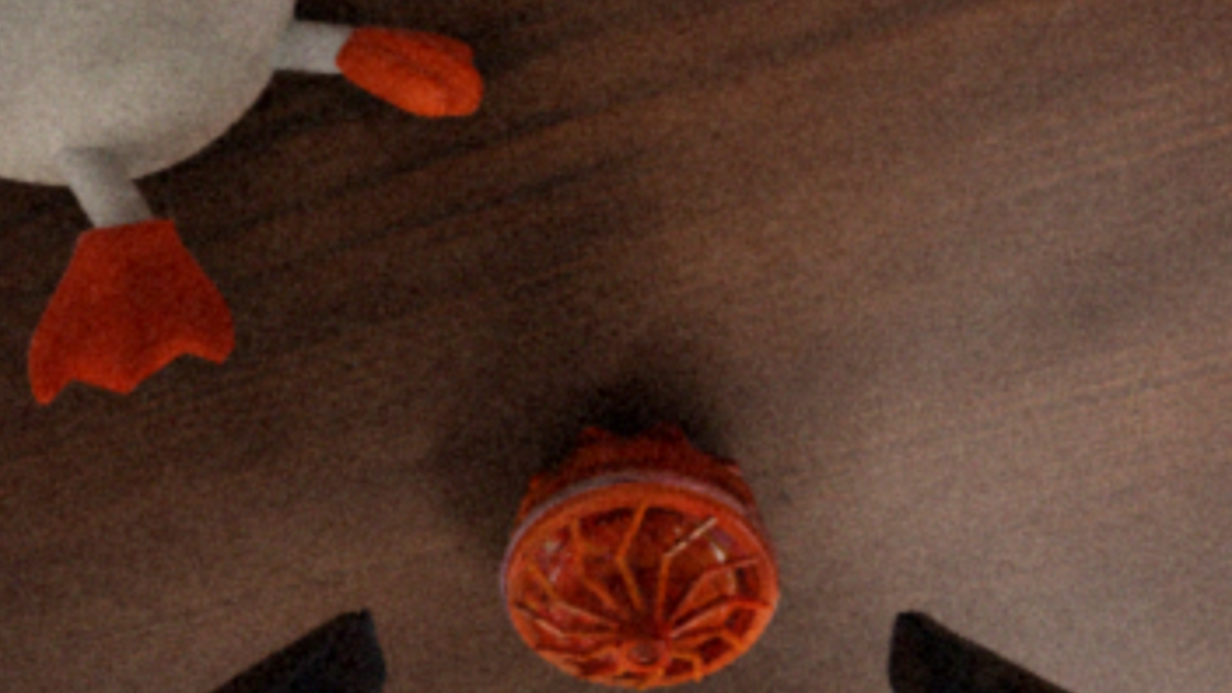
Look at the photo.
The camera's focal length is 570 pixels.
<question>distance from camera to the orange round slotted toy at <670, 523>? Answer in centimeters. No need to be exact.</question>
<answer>It's 10 cm away.</answer>
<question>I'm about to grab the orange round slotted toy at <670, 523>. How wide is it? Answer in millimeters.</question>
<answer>That'd be about 48 mm.</answer>
